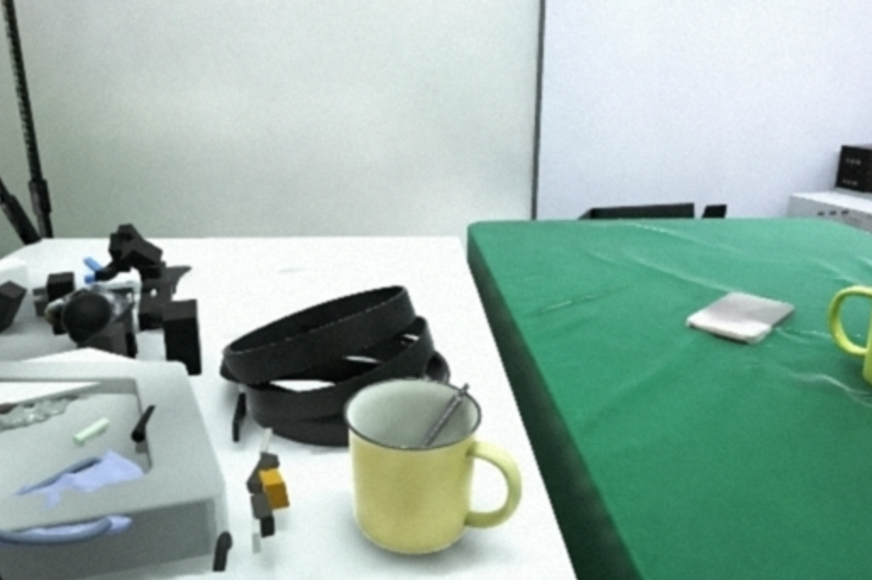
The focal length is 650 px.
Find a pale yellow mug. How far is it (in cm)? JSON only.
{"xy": [391, 474], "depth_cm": 42.3}
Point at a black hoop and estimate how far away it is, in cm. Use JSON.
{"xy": [300, 352], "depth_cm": 57.1}
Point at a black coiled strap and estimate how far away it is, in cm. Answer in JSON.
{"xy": [325, 435], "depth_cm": 56.6}
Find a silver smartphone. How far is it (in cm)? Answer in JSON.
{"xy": [740, 308], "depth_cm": 77.9}
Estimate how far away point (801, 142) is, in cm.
213.3
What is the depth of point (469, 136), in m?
1.953
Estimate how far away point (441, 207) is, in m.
1.992
